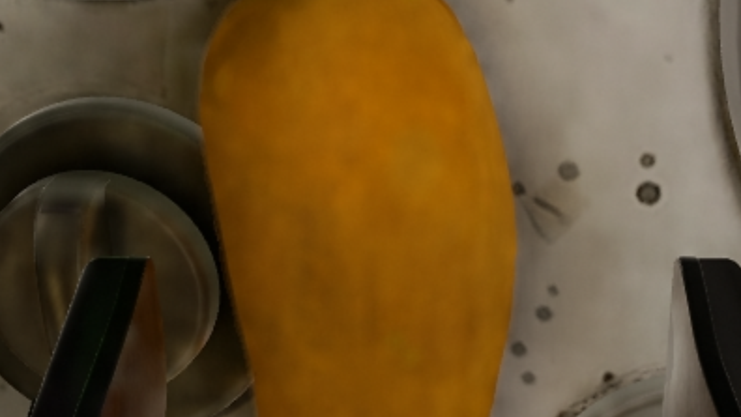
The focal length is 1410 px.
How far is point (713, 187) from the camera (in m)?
0.192
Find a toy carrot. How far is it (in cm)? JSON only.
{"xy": [375, 92], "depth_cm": 15.7}
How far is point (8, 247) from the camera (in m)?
0.201
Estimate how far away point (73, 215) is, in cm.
19.1
